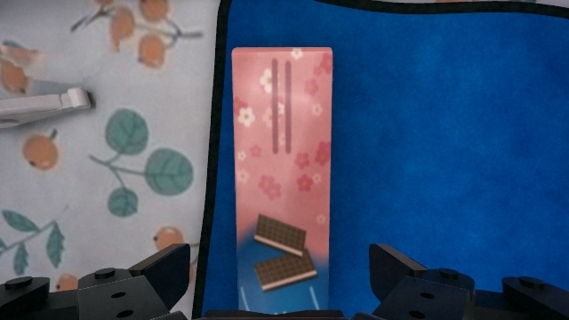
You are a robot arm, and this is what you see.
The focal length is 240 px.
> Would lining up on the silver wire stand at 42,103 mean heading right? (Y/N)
N
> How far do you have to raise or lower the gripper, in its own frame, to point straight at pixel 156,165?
5 centimeters up
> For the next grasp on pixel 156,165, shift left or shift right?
Left
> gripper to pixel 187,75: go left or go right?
Left
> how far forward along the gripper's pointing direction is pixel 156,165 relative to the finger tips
5 centimeters
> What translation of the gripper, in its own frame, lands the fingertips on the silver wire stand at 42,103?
15 centimeters left, 9 centimeters up, 3 centimeters forward
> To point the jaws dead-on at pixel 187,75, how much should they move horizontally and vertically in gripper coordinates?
7 centimeters left, 11 centimeters up
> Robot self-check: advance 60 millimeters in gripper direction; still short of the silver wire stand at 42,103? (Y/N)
N
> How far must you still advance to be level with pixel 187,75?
4 centimeters
